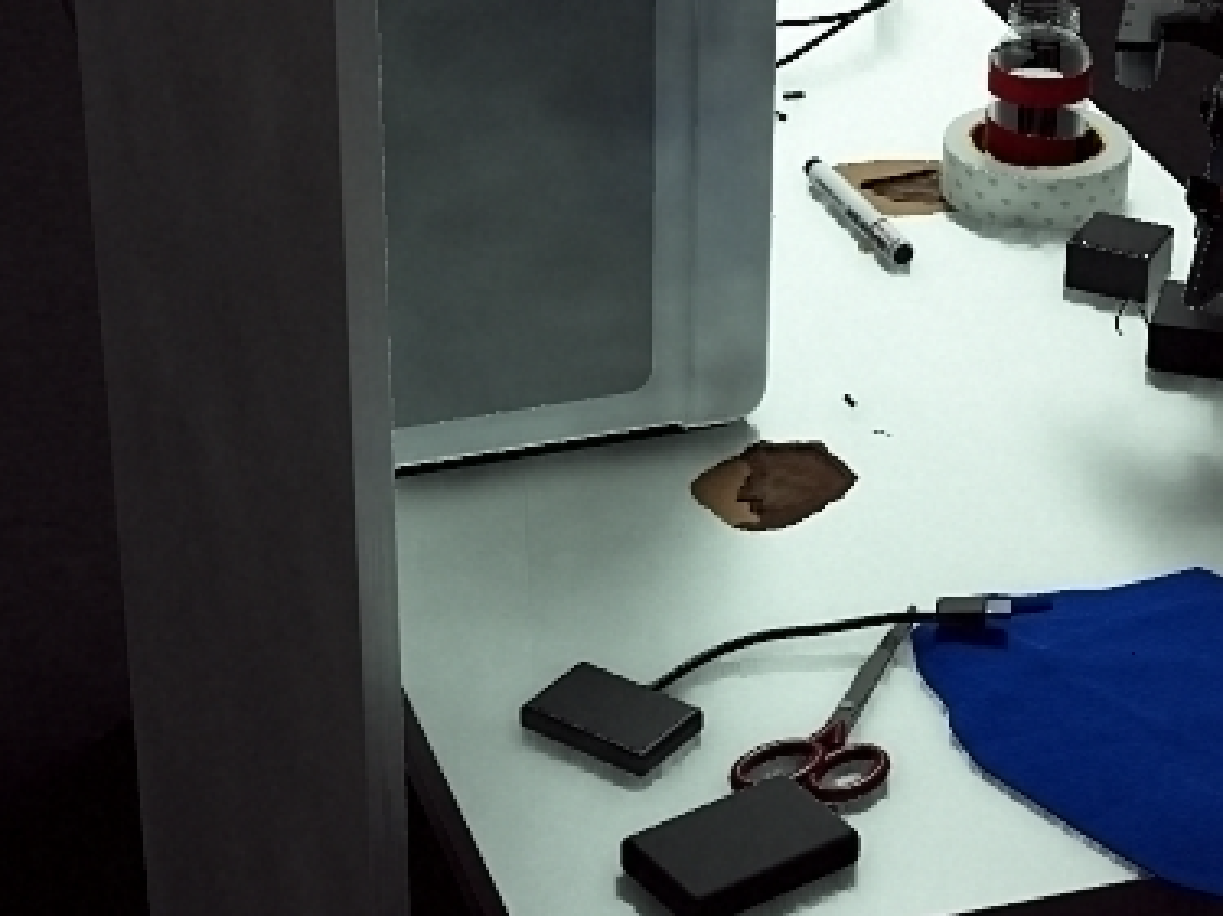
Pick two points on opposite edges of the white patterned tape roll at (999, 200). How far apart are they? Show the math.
Actual size ≈ 11.2 cm
Endpoints: (942, 163), (1128, 174)
Apparent size = √((1128 − 942)² + (174 − 163)²) = 186 px
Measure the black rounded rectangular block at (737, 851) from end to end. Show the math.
Actual size ≈ 9.4 cm
Endpoints: (646, 891), (831, 811)
Apparent size = √((831 − 646)² + (891 − 811)²) = 202 px
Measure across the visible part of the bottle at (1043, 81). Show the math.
Actual size ≈ 6.1 cm
Endpoints: (988, 81), (1092, 81)
Apparent size = 1092 − 988 = 104 px
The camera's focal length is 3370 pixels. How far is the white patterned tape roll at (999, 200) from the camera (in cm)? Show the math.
Distance = focal length × actual size / apparent size = 3370 × 11.2 / 186 = 202.9 cm
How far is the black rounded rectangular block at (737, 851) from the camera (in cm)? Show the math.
Distance = focal length × actual size / apparent size = 3370 × 9.4 / 202 = 156.8 cm
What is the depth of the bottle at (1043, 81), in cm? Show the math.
Distance = focal length × actual size / apparent size = 3370 × 6.1 / 104 = 197.7 cm
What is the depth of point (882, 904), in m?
1.47
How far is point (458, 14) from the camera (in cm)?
166.1
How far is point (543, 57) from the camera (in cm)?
168.4
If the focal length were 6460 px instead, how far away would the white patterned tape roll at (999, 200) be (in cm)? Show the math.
Distance = focal length × actual size / apparent size = 6460 × 11.2 / 186 = 389.0 cm
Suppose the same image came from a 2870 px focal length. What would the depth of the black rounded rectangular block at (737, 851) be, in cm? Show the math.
Distance = focal length × actual size / apparent size = 2870 × 9.4 / 202 = 133.6 cm
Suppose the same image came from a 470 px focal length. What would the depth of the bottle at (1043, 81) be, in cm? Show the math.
Distance = focal length × actual size / apparent size = 470 × 6.1 / 104 = 27.6 cm
